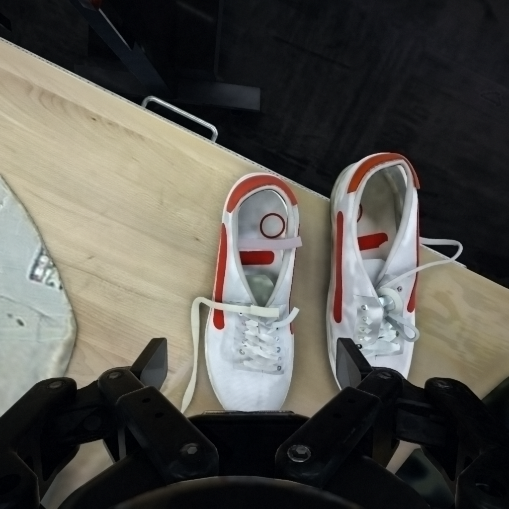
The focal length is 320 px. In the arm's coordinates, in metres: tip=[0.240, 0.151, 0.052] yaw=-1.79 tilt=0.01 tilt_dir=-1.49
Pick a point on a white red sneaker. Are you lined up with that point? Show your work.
White red sneaker: pixel (381, 239)
Spot straight below the gripper: (251, 300)
Error right in the image: about 0.121 m
Error up in the image: about 0.043 m
Image right, in the arm's axes = (cos(yaw), sin(yaw)) = (cos(-1.79), sin(-1.79)) = (-0.217, -0.976)
Image up, in the arm's axes = (-sin(yaw), cos(yaw)) = (0.976, -0.217)
Move = error right * image right + error up * image up = 0.121 * (-0.217, -0.976) + 0.043 * (0.976, -0.217) = (0.016, -0.127) m
New position = tip + move = (0.240, 0.151) + (0.016, -0.127) = (0.256, 0.024) m
Distance to move = sqrt(0.016^2 + (-0.127)^2) = 0.128 m
Lined up (within 0.02 m)? 0.128 >= 0.02, so no
